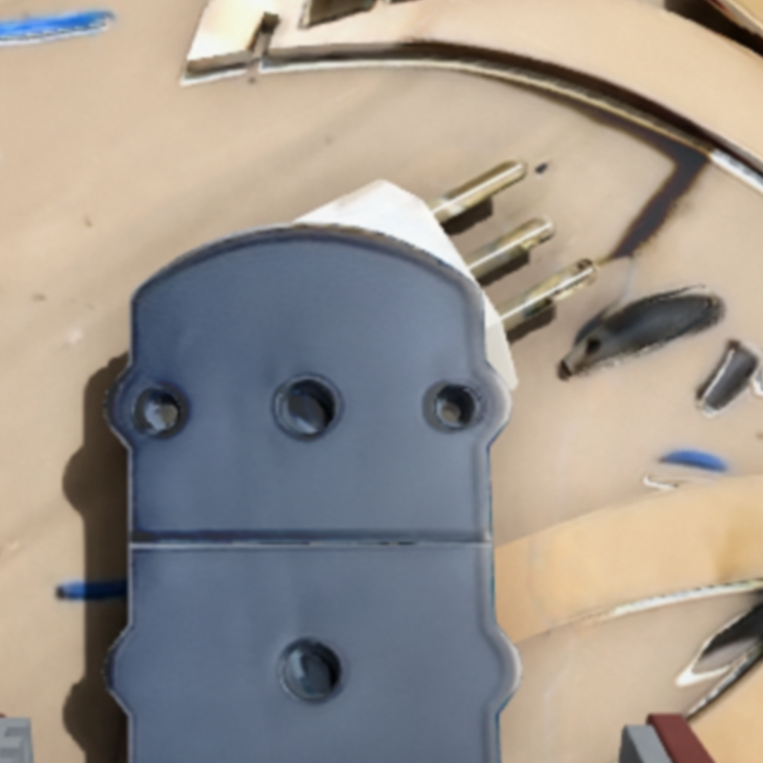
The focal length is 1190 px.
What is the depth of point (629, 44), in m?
0.191
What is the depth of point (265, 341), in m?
0.155
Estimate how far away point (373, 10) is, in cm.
18.8
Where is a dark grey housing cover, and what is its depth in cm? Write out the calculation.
Position in the image: (241, 675)
Opposite edges: (130, 526), (491, 512)
Size in pixels = √((491 − 130)² + (526 − 512)²) = 361 px
True size ≈ 4.6 cm
Distance from the camera = focal length × true size / size in pixels = 1190 × 4.6 / 361 = 15.2 cm
